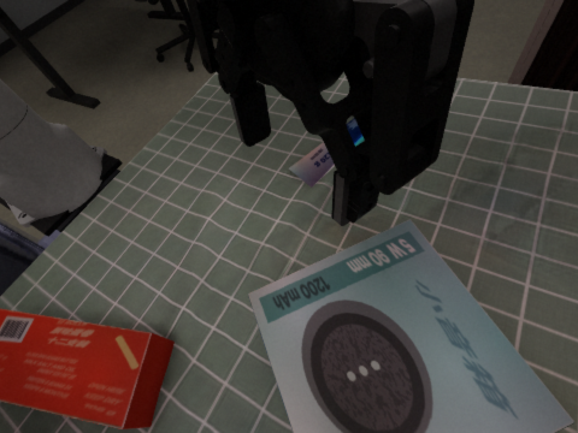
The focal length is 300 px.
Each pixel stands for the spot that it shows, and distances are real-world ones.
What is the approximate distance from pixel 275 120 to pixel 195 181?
0.18m

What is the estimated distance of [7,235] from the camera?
61.2 cm

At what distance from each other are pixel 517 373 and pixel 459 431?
2.16 inches

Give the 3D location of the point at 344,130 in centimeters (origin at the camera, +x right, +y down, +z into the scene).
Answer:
(2.1, -3.3, 11.6)

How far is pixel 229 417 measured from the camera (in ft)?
0.97

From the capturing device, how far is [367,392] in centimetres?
20.8

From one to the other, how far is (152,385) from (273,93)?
0.51m

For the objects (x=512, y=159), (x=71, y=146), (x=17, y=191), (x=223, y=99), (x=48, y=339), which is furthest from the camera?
(x=223, y=99)

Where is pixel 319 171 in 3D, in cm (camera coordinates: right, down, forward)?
(4.4, -6.6, 43.6)

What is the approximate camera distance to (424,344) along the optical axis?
0.22 meters

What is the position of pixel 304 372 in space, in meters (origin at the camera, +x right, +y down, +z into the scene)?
(0.011, 0.116, 0.222)

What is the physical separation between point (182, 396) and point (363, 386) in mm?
203

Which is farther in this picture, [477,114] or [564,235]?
[477,114]

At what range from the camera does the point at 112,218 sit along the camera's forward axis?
471 millimetres

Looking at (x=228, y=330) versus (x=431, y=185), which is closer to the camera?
(x=228, y=330)

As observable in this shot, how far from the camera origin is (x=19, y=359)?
31.4 cm

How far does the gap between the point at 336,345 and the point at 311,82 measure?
0.19m

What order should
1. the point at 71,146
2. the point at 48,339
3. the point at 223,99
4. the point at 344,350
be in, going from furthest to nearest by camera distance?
the point at 223,99
the point at 71,146
the point at 48,339
the point at 344,350

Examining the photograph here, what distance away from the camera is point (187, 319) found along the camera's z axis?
0.35 metres

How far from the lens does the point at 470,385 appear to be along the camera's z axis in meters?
0.20

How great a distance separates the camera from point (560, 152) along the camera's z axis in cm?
39.3

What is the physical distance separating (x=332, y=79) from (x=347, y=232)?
0.28m

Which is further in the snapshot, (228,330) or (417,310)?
(228,330)
